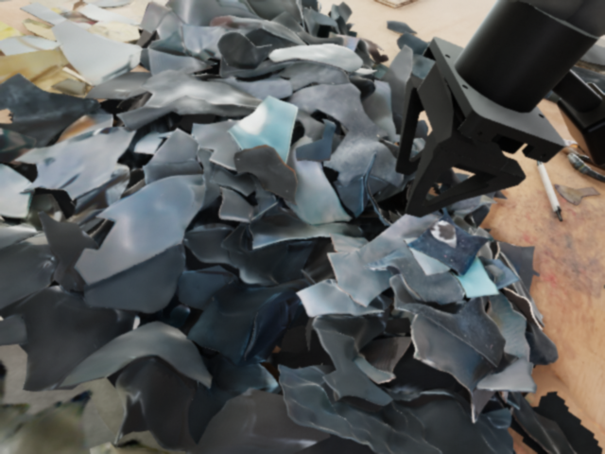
- Can you estimate how far the irregular scrap at pixel <252, 158> is from point <446, 391>? Reply in plain English.
- The distance separating point <446, 391> and the irregular scrap at pixel <252, 158> is roughly 0.271 metres.
- Distance from camera to the irregular scrap at pixel <252, 158>: does it exceed 0.1 metres?
- yes
- Point <303, 105> is how far from the camera? Reply in plain English.
- Looking through the camera, point <303, 105> is about 0.419 metres away.
- How far back from the lens is point <83, 86>? Reply in plain English.
- The range from the camera to point <83, 86> is 0.495 metres.
- Tell me the distance between the camera and point <212, 25>. Reply in plain English.
- From the viewpoint of this photo, point <212, 25> is 0.518 metres away.
